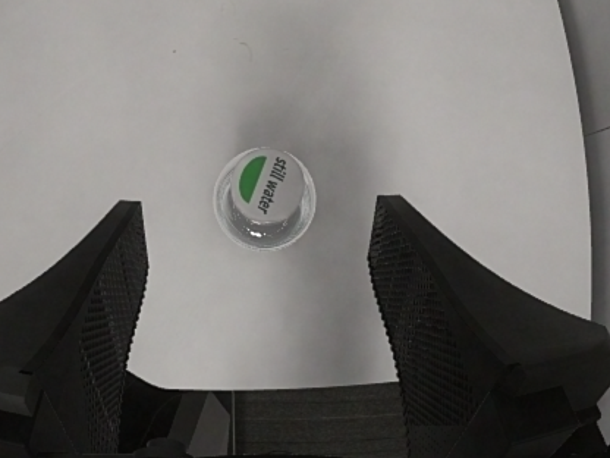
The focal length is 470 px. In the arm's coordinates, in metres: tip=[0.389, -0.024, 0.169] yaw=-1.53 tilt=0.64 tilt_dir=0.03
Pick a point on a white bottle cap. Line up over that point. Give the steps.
White bottle cap: pixel (266, 184)
Spot straight below the gripper: (257, 233)
Gap right in the picture ≈ 0.004 m
Gap up in the picture ≈ 0.020 m
Picture right, in the arm's axes = (cos(yaw), sin(yaw)) = (cos(-1.53), sin(-1.53)) = (0.041, -0.999)
Picture up, in the arm's axes = (-sin(yaw), cos(yaw)) = (0.999, 0.041)
Move = gap right × picture right + gap up × picture up = 0.004 × (0.041, -0.999) + 0.020 × (0.999, 0.041) = (0.020, -0.003) m
Goal = tip + move = (0.389, -0.024) + (0.020, -0.003) = (0.409, -0.027) m
Length of the move = √(0.020² + (-0.003)²) = 0.02022 m
Lined up before the move (within 0.02 m)? 0.02022 ≥ 0.02, so no
